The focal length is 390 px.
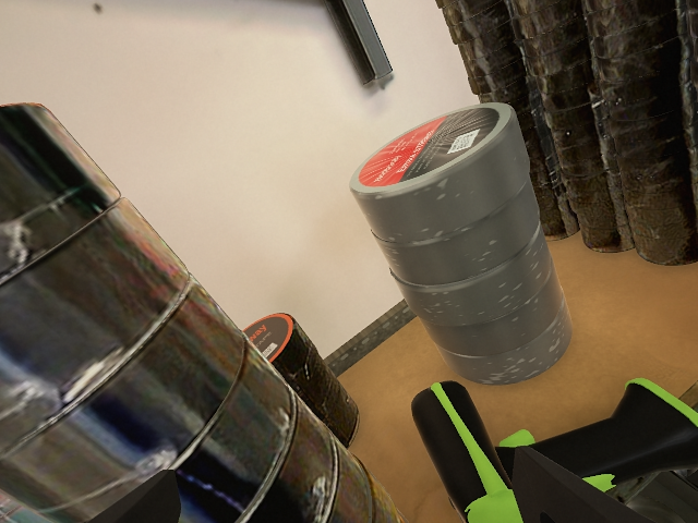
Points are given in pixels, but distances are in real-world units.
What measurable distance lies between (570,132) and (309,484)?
403 millimetres

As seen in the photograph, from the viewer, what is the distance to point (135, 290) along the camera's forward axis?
0.538ft

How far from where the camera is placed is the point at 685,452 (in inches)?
10.25

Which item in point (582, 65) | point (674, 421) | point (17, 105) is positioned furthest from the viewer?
point (582, 65)

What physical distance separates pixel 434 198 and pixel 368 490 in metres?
0.216

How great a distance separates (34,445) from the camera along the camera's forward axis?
0.474 ft

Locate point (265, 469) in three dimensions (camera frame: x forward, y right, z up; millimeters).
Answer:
(201, -43, -107)

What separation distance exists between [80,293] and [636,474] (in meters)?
0.351

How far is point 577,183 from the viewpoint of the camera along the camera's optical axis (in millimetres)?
434

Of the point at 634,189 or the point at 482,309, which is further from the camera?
the point at 634,189

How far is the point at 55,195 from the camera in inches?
5.84

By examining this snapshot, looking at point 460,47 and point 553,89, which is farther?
point 460,47

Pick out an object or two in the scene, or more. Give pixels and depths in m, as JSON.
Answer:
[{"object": "grey duct tape roll", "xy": [397, 187], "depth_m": 0.292}]

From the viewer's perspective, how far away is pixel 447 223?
29.6 centimetres

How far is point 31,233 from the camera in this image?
139mm

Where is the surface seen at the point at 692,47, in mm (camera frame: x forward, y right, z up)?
(303, 266, 166)

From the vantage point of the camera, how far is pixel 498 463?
0.935ft

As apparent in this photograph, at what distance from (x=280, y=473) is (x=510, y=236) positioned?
0.785 ft
